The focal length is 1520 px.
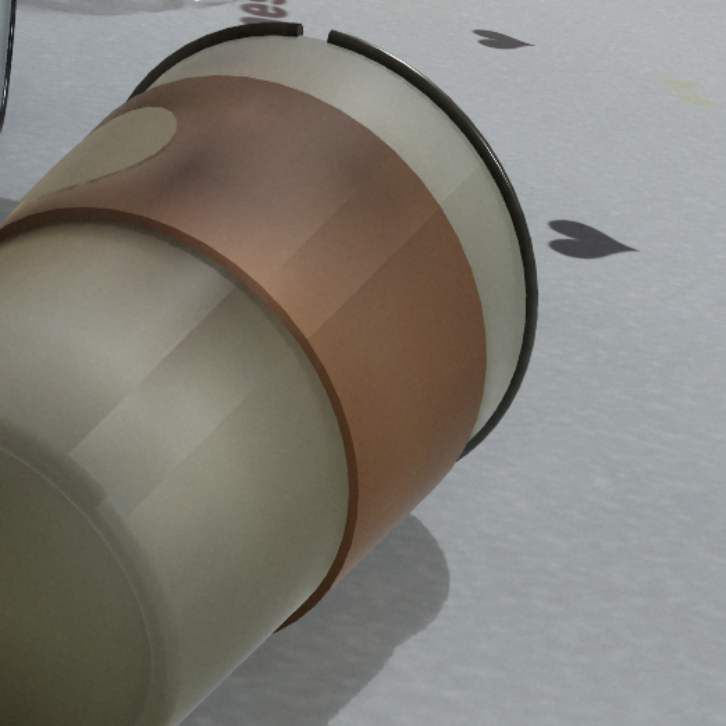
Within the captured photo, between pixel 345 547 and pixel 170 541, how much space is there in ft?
0.137

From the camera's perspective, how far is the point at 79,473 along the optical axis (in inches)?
6.63

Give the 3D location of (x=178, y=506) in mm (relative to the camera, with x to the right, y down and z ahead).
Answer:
(-21, 17, 175)

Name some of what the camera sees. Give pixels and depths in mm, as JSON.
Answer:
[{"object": "cream cup", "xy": [219, 381], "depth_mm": 186}]

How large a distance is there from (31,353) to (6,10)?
0.922 ft

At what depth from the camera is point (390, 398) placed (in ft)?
0.684

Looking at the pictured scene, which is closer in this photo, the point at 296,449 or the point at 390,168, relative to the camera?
the point at 296,449

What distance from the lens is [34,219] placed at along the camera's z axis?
0.204 metres

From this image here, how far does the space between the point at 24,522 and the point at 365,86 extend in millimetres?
91

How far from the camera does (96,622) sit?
0.179 m

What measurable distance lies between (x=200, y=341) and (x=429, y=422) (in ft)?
0.149

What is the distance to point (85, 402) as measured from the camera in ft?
0.570

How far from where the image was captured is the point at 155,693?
179 millimetres

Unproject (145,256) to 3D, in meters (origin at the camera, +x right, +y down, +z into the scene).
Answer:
(-0.027, -0.013, 0.193)

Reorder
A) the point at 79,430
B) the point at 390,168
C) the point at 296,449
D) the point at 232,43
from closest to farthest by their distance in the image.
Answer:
1. the point at 79,430
2. the point at 296,449
3. the point at 390,168
4. the point at 232,43

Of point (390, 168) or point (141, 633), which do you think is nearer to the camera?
point (141, 633)

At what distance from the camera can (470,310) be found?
22.7cm

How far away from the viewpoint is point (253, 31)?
0.798ft
